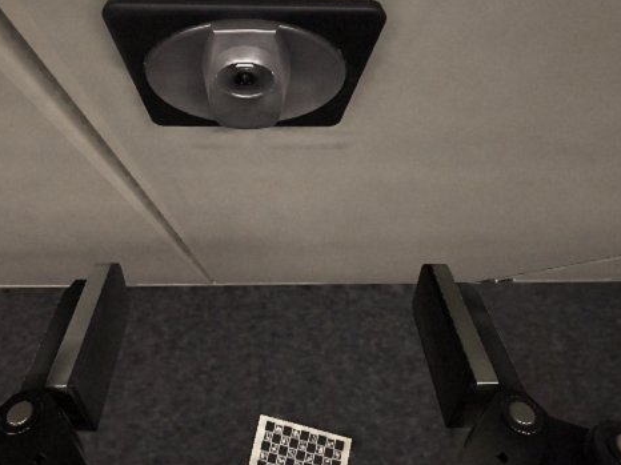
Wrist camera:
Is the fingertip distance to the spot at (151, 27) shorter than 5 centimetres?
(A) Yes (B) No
B
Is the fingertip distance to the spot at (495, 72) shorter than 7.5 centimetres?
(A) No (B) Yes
A
